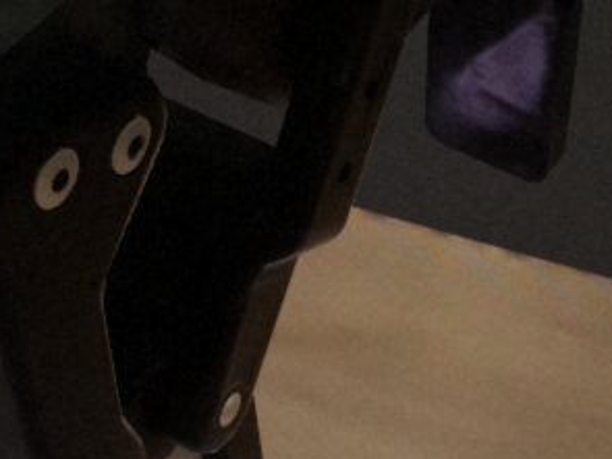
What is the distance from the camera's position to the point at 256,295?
164 mm

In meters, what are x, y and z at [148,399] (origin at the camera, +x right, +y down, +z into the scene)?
(-0.017, 0.018, 0.166)

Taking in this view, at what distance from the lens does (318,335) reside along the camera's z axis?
12.60 inches

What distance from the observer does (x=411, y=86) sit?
1.89 m

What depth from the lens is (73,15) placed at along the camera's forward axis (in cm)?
13.1

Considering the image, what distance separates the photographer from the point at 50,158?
120 mm

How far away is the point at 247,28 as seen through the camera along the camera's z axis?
0.15 metres

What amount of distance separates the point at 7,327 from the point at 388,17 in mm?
51

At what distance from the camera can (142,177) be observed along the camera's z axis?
133 mm

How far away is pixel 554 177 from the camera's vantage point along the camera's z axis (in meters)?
1.79

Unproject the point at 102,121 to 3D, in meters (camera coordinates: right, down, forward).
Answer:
(-0.016, -0.009, 0.124)

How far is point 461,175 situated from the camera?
5.858 feet

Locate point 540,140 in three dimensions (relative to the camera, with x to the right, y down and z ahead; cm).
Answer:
(3.6, -1.4, 24.3)

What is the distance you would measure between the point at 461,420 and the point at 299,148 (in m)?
0.16
